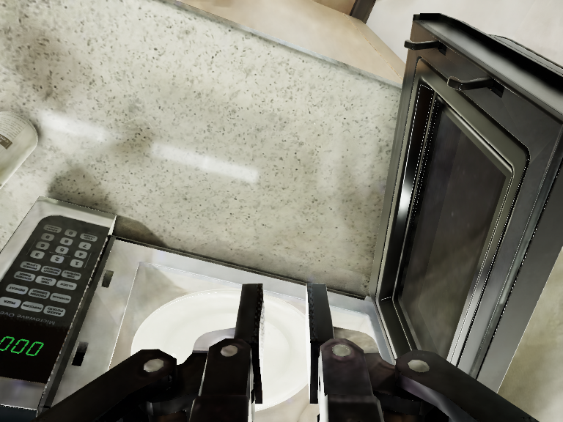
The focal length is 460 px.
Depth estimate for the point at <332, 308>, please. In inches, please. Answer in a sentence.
Looking through the camera, the point at <332, 308> is about 24.8 in away.
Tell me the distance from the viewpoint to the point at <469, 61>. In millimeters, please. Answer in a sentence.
The camera is separated from the point at <469, 61> by 346 mm.
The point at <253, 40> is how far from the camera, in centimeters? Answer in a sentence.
The point at <253, 40> is at a depth of 47.7 cm.
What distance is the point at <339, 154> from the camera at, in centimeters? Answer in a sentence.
The point at <339, 154> is at a depth of 55.8 cm.
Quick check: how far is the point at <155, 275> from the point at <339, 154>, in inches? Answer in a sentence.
distance from the point at <155, 275> to the point at <339, 154> is roughly 10.8 in
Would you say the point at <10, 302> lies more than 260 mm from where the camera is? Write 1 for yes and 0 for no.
1
